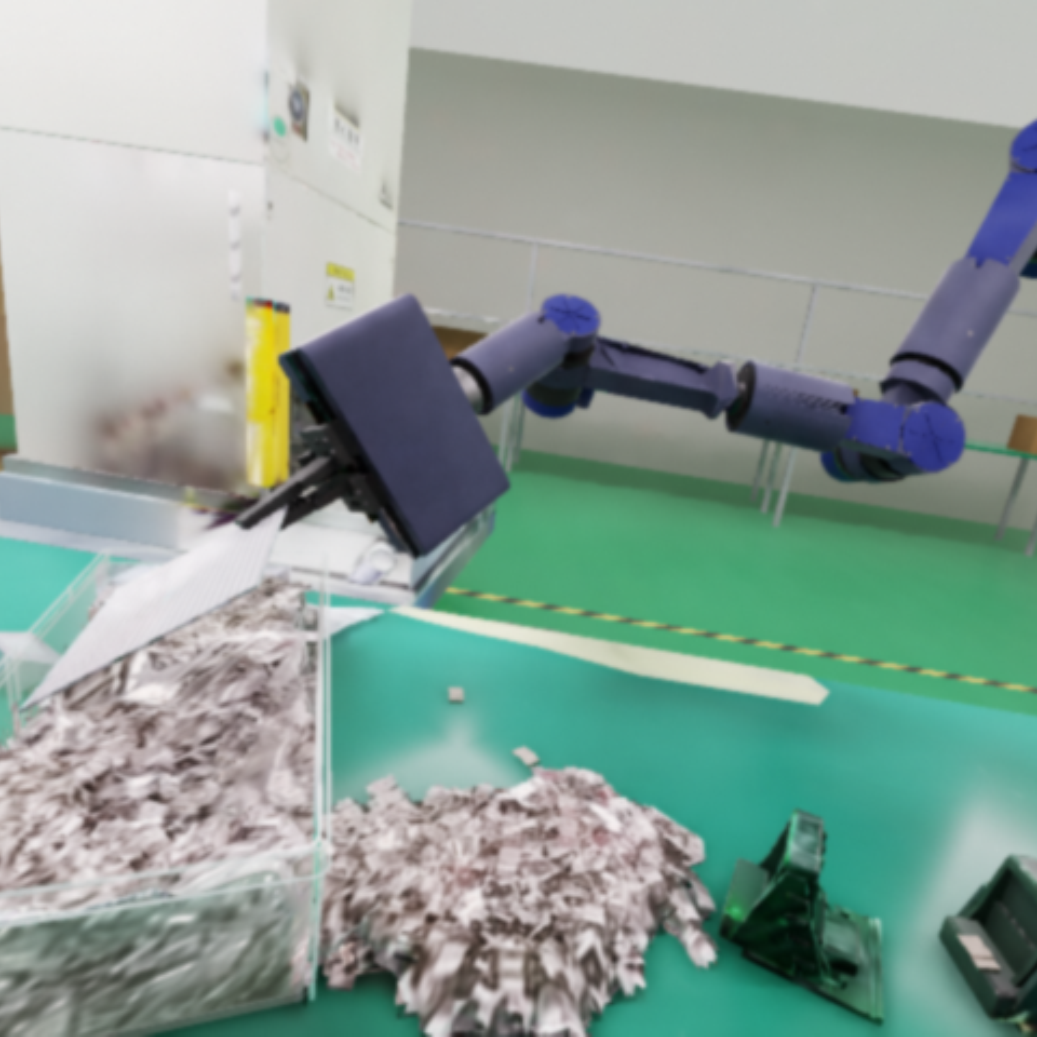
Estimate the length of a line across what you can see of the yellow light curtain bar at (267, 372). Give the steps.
Physical size ≈ 18.3 cm
Edge pixels: (267, 300), (267, 487)
Apparent size = 487 − 300 = 187 px
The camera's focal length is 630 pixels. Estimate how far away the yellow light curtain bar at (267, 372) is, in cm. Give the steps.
Depth = focal length × physical size / apparent size = 630 × 18.3 / 187 = 61.7 cm
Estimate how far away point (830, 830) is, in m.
0.38
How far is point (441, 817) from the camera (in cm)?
33.6
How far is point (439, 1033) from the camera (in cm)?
23.6
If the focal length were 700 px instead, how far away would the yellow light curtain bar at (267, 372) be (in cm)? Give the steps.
Depth = focal length × physical size / apparent size = 700 × 18.3 / 187 = 68.5 cm
